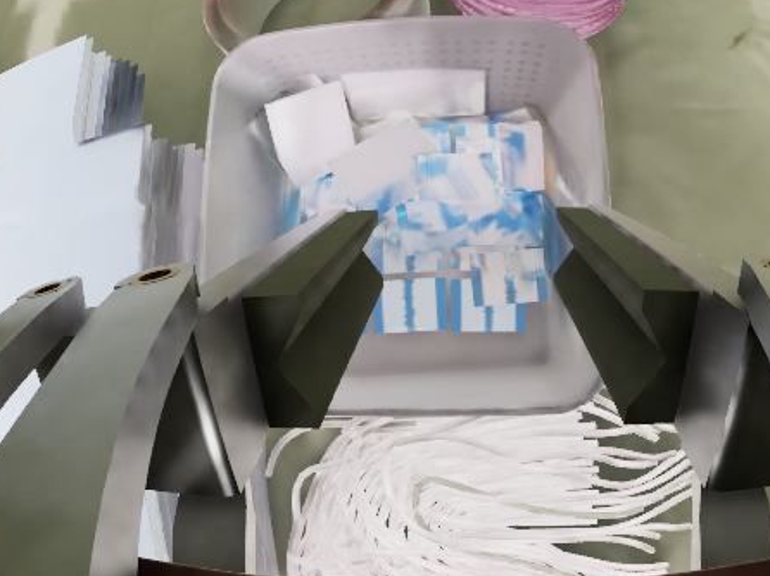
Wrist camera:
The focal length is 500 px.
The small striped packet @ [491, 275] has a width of twenty-one millimetres.
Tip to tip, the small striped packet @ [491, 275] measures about thirty-one millimetres.
